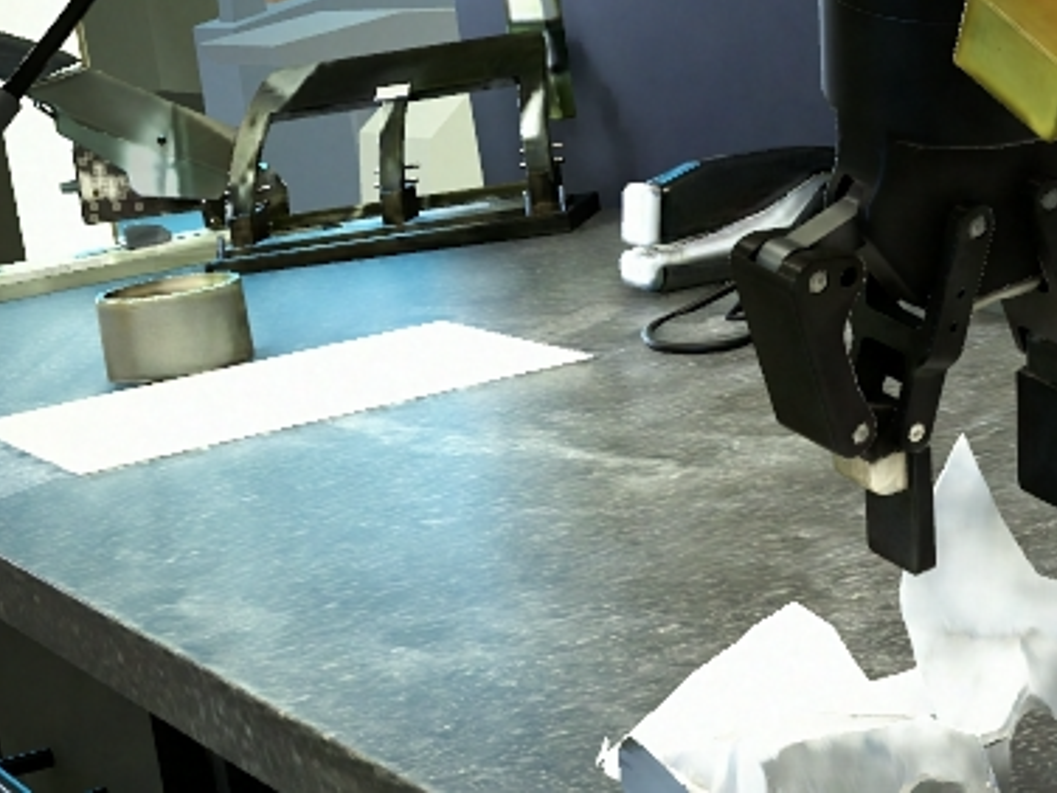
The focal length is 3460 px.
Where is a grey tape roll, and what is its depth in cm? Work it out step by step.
Pixel: (153, 333)
Edges: (101, 341), (246, 313)
Size in pixels = sqrt((246 - 101)**2 + (341 - 313)**2) = 148 px
True size ~ 8.3 cm
Depth = focal length * true size / size in pixels = 3460 * 8.3 / 148 = 194.0 cm
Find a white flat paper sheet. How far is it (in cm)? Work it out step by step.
Pixel: (198, 397)
Edges: (25, 450), (519, 340)
Size in pixels = sqrt((519 - 25)**2 + (450 - 340)**2) = 506 px
True size ~ 27.6 cm
Depth = focal length * true size / size in pixels = 3460 * 27.6 / 506 = 188.7 cm
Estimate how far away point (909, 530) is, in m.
0.912
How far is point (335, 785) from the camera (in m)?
1.173
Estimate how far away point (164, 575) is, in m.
1.464
